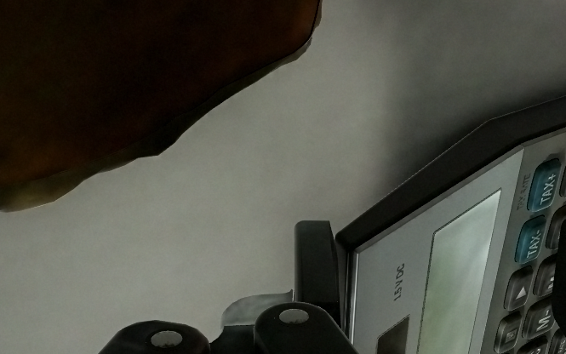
The camera's distance to the point at (456, 179) comes out to 17.8 centimetres.
The distance from the point at (362, 259) to the point at (60, 69) is 8.7 centimetres.
The point at (362, 259) is at a depth of 16.3 centimetres.
The 3D distance between the point at (88, 81) and the point at (456, 179) comes to 10.3 centimetres.
